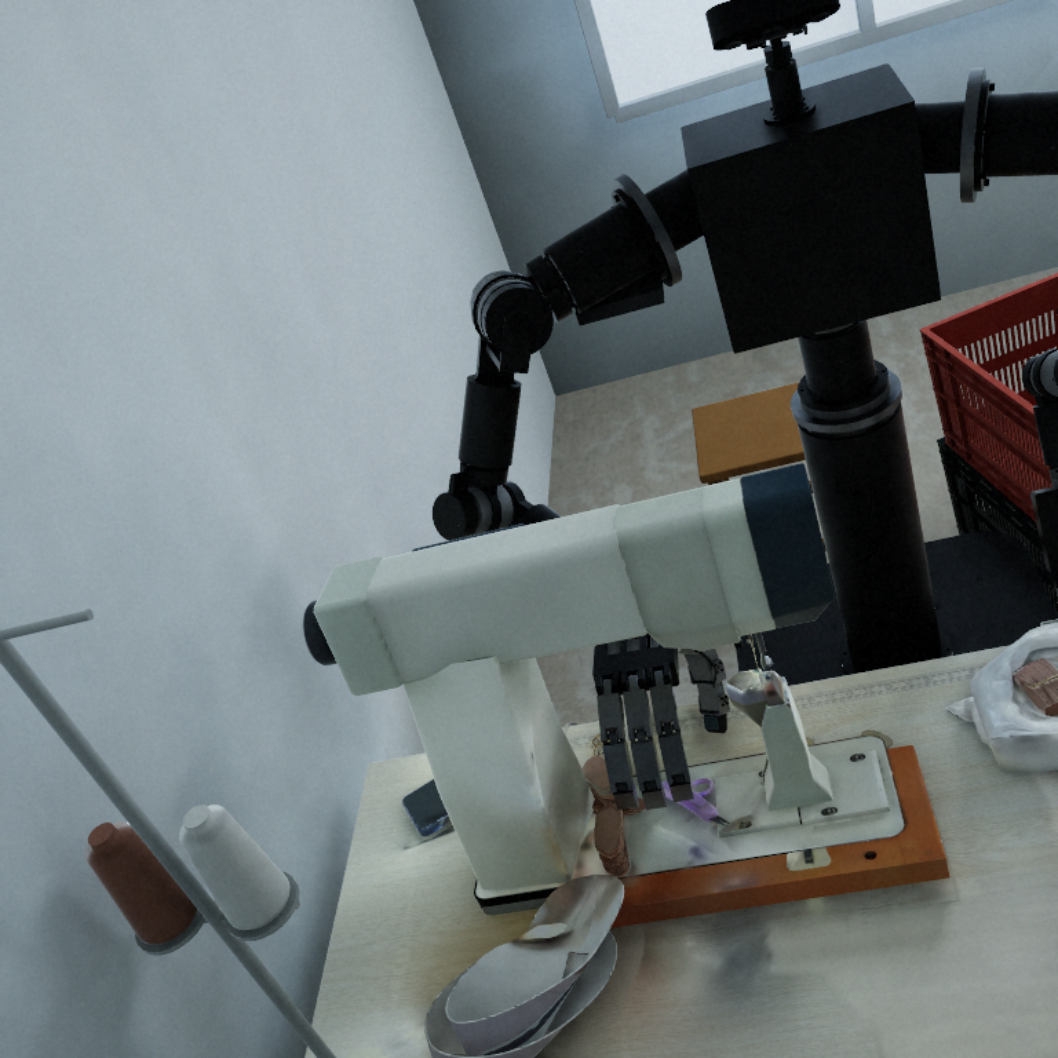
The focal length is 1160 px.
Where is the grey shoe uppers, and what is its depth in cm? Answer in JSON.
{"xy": [506, 1015], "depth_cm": 119.7}
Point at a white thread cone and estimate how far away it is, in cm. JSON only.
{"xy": [223, 850], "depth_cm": 104.6}
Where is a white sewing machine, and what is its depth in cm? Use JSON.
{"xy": [525, 792], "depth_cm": 132.9}
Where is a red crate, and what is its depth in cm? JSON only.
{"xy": [1002, 437], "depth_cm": 238.1}
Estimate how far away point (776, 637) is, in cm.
221.1
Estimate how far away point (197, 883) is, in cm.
110.9
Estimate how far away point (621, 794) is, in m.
1.357
